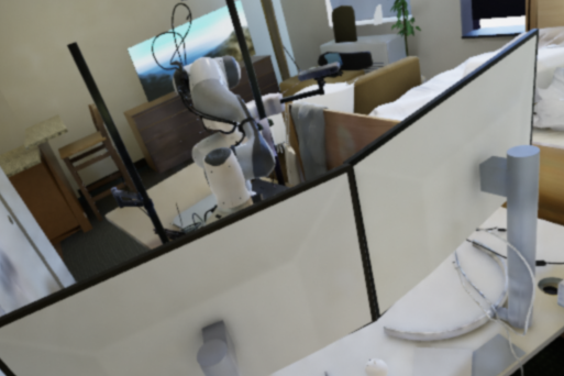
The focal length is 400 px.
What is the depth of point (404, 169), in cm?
69.6
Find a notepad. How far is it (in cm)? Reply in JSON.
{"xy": [449, 369], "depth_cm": 87.4}
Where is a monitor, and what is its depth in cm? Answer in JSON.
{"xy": [117, 327], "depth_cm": 60.9}
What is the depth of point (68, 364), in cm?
61.7
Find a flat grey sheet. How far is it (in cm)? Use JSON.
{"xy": [502, 356], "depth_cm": 86.2}
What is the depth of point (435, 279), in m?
1.10
